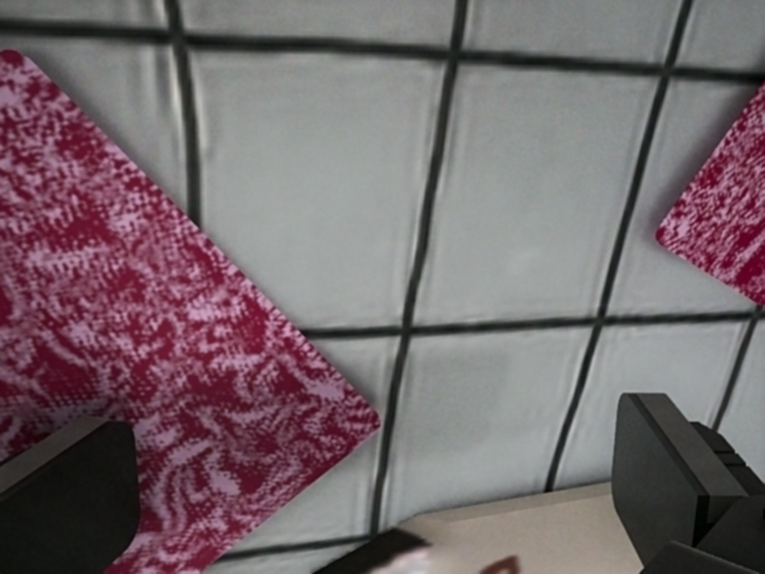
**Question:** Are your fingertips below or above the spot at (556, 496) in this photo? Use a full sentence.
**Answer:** The fingertips appear above the spot at (556, 496) in the photo.

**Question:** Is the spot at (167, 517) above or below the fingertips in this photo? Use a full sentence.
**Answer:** The spot at (167, 517) appears below the fingertips in the photo.

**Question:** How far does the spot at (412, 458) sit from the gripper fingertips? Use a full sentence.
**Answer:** The gap from the gripper tips to the spot at (412, 458) is around 1.6 centimeters.

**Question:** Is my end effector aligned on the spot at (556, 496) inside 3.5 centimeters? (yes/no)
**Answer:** no

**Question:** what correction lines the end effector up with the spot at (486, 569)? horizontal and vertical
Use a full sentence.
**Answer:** To line the gripper up with the spot at (486, 569), it should move 2.4 centimeters right and 4.1 centimeters down.

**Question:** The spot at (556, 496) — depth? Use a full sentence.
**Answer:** The camera sees the spot at (556, 496) at a depth of 18.0 centimeters.

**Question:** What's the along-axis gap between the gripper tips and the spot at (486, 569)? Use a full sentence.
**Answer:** Counting only the direction the gripper points, the spot at (486, 569) is ahead of the jaw tips by 1.7 centimeters.

